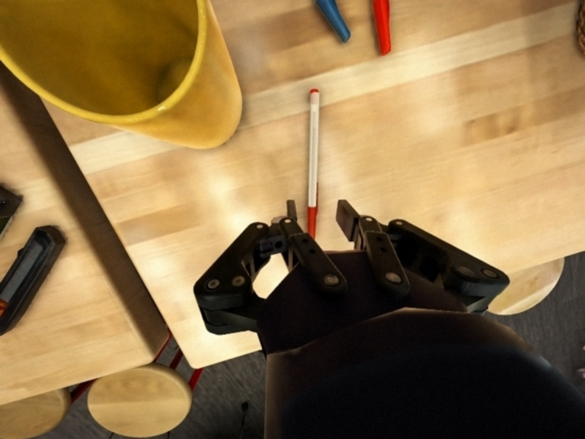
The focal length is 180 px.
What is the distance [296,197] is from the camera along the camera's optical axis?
0.636ft

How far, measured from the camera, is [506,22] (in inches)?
6.78

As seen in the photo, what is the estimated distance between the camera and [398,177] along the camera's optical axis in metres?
0.198

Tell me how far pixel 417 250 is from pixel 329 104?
153mm

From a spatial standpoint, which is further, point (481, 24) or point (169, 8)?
point (481, 24)

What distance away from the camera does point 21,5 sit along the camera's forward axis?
7.7cm

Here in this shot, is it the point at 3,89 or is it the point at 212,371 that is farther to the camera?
the point at 212,371

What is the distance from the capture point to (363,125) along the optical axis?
183 mm

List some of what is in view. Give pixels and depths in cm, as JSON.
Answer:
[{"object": "utility knife", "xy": [34, 260], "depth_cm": 17.5}, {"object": "white pen", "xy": [314, 100], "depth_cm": 16.4}]

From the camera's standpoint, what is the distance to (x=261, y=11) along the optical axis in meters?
0.155

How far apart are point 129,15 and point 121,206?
15.1 cm

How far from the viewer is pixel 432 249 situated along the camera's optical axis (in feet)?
0.322

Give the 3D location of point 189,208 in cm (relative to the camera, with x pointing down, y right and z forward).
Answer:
(-1.2, -10.8, 18.7)

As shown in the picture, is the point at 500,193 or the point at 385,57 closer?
the point at 385,57

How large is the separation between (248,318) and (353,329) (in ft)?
0.150

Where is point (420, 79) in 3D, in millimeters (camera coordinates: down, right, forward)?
(-139, 127, 177)

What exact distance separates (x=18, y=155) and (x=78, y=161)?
0.162 feet

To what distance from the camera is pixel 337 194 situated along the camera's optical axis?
19.7 centimetres
